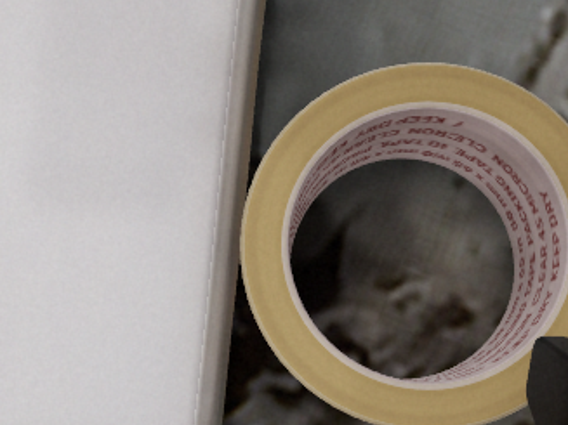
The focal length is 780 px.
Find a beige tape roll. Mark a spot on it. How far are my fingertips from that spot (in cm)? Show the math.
Where the fingertips would meet: pixel (243, 370), depth ≈ 11.8 cm
Beige tape roll: pixel (553, 245), depth ≈ 21.2 cm
Forward = object depth − fingertip depth = 21.2 − 11.8 = 9.4 cm
Right of the fingertips ≈ 8.4 cm
Down from the fingertips ≈ -2.8 cm
Distance = √(forward² + right² + down²) = √(9.4² + 8.4² + (-2.8)²) = 12.9 cm
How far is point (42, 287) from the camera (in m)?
0.21
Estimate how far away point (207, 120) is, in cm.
20.9
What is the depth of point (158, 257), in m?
0.21
